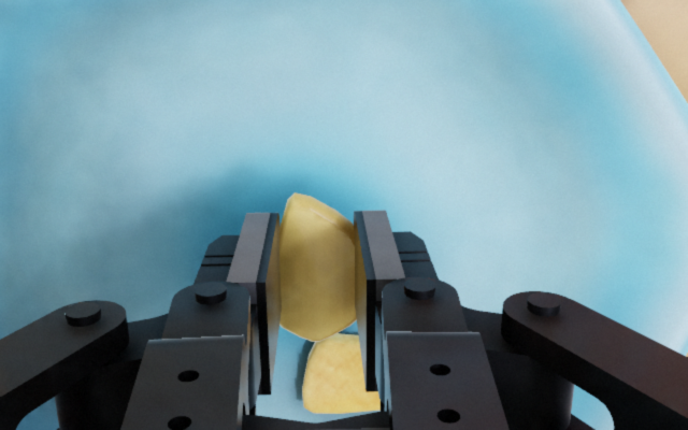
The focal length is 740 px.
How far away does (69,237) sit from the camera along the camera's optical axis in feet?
0.647

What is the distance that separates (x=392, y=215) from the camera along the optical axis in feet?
0.662

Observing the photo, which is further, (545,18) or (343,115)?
(343,115)

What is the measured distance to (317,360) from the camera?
0.685ft

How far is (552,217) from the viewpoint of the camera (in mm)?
197

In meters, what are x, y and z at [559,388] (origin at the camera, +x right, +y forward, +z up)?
(0.032, 0.111, -0.026)

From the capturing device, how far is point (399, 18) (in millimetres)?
177

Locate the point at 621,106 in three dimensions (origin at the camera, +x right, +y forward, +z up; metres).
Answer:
(0.063, 0.170, 0.025)

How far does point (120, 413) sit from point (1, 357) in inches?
0.77

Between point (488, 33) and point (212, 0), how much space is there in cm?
6.5

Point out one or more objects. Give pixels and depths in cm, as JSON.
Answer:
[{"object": "potato slice", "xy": [325, 268], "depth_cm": 15.9}]

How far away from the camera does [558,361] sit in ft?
0.338

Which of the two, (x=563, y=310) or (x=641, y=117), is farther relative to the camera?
(x=641, y=117)

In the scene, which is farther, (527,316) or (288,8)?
(288,8)

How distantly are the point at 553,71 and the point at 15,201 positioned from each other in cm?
13.5

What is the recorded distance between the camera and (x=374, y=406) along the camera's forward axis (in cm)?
21.3

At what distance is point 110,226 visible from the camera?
0.199m

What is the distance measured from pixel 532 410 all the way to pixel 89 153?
129 mm
